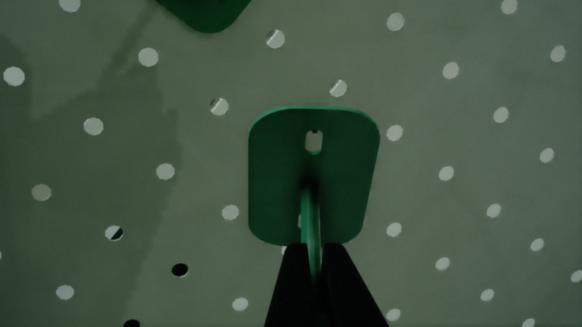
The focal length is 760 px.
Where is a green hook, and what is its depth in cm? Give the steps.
Position in the image: (329, 209)
Edge pixels: (248, 199), (363, 223)
Size in the image = sqrt((363 - 248)^2 + (223 - 199)^2) = 117 px
True size: about 2.5 cm
Depth = focal length * true size / size in the image = 760 * 2.5 / 117 = 16.2 cm
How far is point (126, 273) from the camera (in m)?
0.242
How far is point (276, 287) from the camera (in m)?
0.116
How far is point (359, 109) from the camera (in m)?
0.235
